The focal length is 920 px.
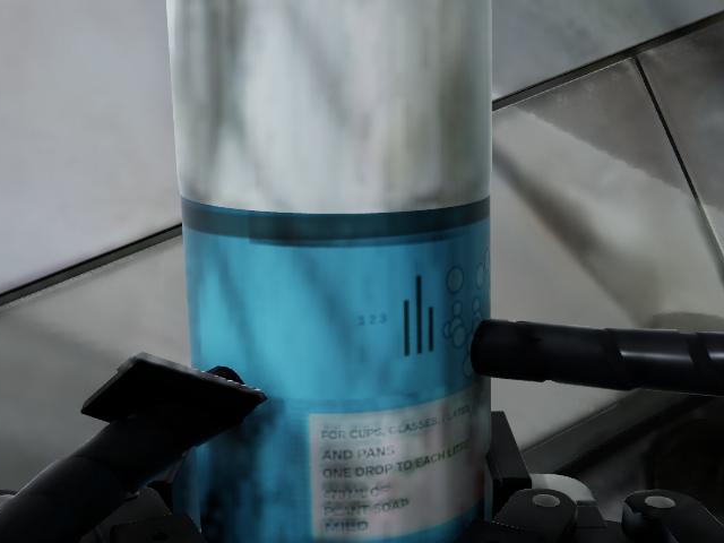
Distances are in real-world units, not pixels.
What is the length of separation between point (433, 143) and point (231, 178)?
1.37 inches

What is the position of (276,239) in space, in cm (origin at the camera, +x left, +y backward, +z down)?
(1.4, -15.5, -0.5)

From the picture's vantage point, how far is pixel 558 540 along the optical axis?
14.6 centimetres

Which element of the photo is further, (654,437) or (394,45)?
(654,437)

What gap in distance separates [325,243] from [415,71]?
0.03 metres

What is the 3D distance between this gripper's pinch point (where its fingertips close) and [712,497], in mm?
204

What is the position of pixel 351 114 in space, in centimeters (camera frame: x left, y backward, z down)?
(0.2, -14.9, -2.5)

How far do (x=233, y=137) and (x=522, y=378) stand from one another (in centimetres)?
7.0

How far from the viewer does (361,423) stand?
0.527ft

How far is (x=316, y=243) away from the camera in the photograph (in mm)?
153

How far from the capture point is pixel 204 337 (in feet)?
0.56

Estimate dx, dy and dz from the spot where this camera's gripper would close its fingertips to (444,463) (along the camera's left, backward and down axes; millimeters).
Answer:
(-18, 43, -6)

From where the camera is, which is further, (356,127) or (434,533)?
(434,533)

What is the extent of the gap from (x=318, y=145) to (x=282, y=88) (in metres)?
0.01

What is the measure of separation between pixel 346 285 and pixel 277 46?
4.1cm

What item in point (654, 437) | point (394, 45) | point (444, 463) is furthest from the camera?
point (654, 437)

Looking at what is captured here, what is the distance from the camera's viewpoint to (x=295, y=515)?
16.5cm

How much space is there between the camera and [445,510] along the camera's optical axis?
171mm

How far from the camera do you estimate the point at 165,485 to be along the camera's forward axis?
0.17 metres

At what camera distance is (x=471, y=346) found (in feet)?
0.56

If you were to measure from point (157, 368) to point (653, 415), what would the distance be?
0.31 metres

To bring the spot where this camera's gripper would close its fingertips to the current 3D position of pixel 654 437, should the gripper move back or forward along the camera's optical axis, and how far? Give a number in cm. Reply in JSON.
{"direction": "forward", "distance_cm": 18.5}

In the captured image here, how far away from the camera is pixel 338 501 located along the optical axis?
16.3 cm

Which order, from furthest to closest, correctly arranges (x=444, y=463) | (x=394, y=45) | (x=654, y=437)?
(x=654, y=437) → (x=444, y=463) → (x=394, y=45)

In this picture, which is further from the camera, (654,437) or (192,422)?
(654,437)

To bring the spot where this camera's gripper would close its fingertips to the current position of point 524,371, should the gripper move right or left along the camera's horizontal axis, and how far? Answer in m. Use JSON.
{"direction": "right", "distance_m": 0.034}

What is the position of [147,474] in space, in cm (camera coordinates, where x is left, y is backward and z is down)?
(3.5, -15.1, 3.3)
